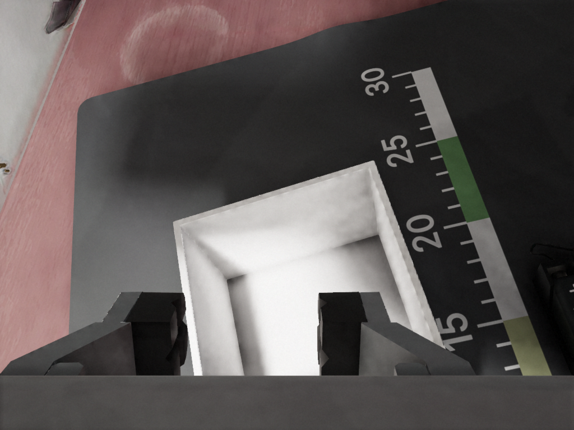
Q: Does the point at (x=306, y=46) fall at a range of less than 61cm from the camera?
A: yes
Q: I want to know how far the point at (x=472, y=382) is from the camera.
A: I'd estimate 8.2cm.
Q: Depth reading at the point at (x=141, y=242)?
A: 30.0cm from the camera.
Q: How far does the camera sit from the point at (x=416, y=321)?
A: Close to 21.9cm.
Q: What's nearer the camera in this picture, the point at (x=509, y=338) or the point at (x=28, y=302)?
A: the point at (x=509, y=338)
